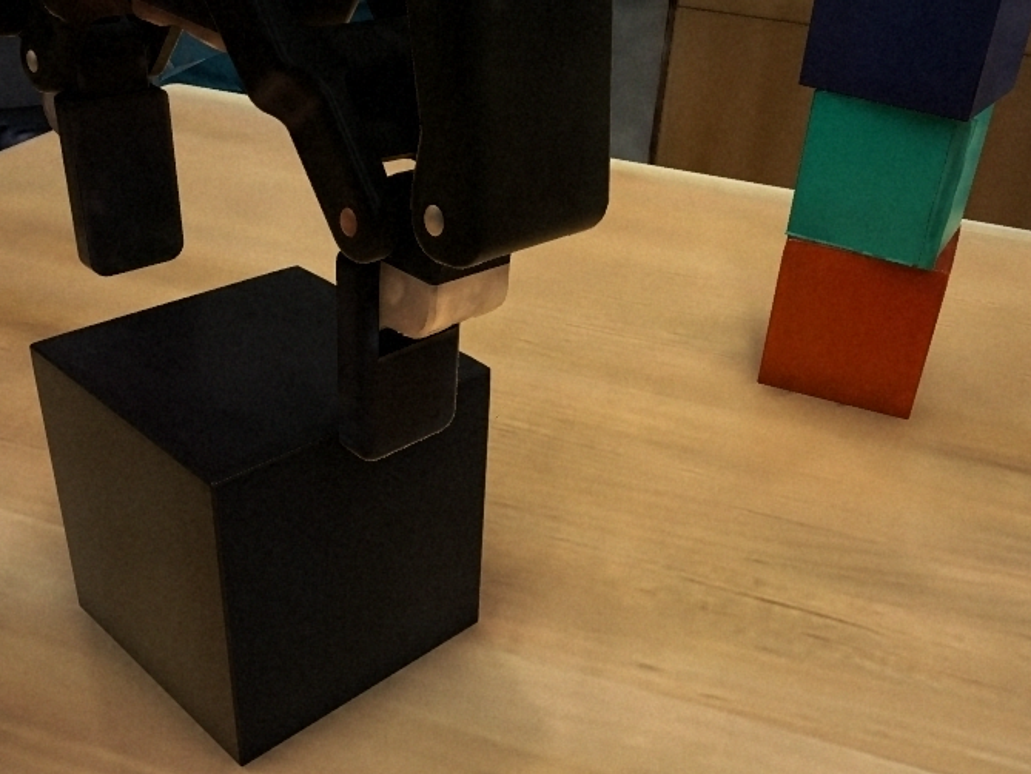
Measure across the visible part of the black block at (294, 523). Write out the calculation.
Real size ≈ 9.4 cm
Edges: (225, 285), (347, 702)
Size in the image = √((347 - 225)² + (702 - 285)²) = 434 px
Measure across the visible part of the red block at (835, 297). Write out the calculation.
Real size ≈ 5.0 cm
Edges: (776, 283), (936, 322)
Size in the image = √((936 - 776)² + (322 - 283)²) = 165 px
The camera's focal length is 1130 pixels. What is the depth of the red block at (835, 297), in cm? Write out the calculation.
Depth = focal length · real size / size in the image = 1130 · 5.0 / 165 = 34.2 cm
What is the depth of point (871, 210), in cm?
33.3
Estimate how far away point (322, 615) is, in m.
0.223
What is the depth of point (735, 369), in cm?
38.2
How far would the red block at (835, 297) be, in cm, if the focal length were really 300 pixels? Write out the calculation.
Depth = focal length · real size / size in the image = 300 · 5.0 / 165 = 9.1 cm
